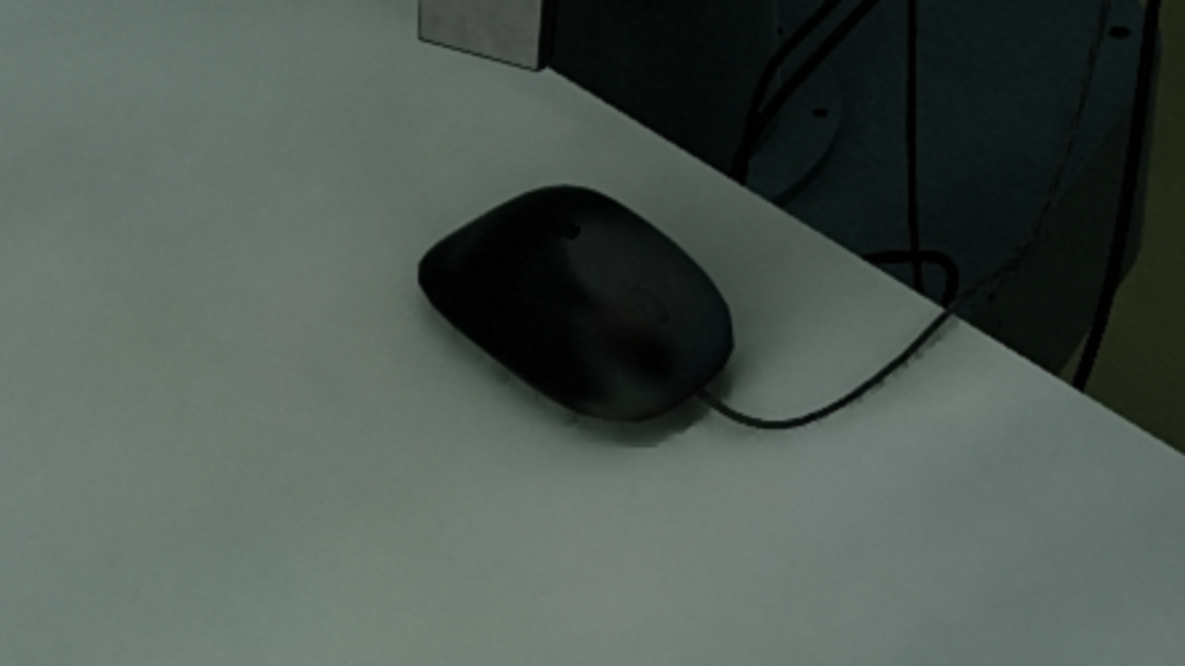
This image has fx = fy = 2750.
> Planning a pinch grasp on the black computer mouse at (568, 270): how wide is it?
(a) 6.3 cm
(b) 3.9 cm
(a) 6.3 cm
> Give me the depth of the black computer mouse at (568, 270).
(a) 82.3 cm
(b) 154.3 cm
(a) 82.3 cm
